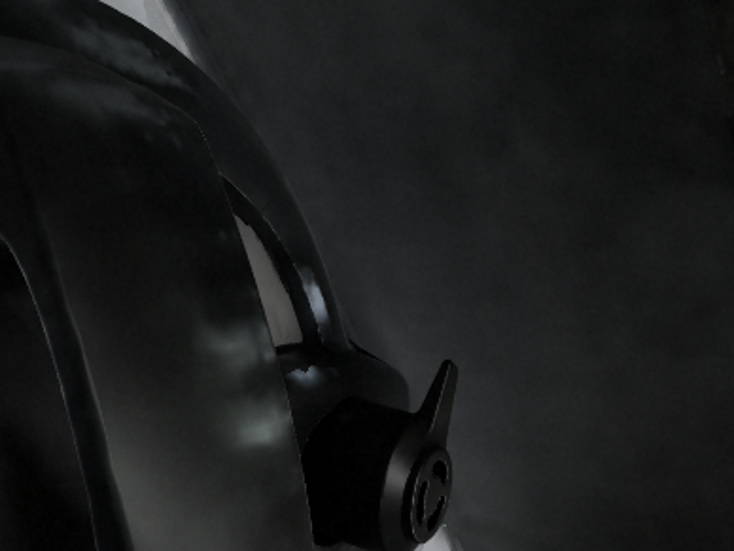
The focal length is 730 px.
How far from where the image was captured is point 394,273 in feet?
0.742

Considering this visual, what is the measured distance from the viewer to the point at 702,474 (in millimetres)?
208

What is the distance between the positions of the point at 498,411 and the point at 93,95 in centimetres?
19.0

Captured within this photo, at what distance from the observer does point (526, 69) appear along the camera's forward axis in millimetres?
155

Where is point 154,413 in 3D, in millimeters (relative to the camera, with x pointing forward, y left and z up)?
(70, 21, -14)

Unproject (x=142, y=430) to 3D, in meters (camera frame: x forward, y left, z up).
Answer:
(0.069, 0.022, -0.015)

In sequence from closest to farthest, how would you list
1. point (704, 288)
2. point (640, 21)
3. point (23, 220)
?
1. point (23, 220)
2. point (640, 21)
3. point (704, 288)

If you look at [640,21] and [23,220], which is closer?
[23,220]

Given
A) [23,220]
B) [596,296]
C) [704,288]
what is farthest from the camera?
[596,296]

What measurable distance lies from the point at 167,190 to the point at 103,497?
0.124 ft

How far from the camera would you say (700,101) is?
13.7 cm

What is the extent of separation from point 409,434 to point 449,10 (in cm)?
9.1

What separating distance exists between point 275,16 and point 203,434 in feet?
0.450

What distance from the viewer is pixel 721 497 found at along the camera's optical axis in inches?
8.25

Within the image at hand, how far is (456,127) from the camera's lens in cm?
17.6

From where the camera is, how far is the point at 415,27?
16.3cm

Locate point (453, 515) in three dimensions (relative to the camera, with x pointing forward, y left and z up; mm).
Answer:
(314, -40, -107)

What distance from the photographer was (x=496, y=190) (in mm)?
183

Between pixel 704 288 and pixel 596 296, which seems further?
pixel 596 296

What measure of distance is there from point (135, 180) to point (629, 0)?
10.3cm

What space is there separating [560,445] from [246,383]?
7.15 inches

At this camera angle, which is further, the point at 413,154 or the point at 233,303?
the point at 413,154

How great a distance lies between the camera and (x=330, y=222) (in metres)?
0.226
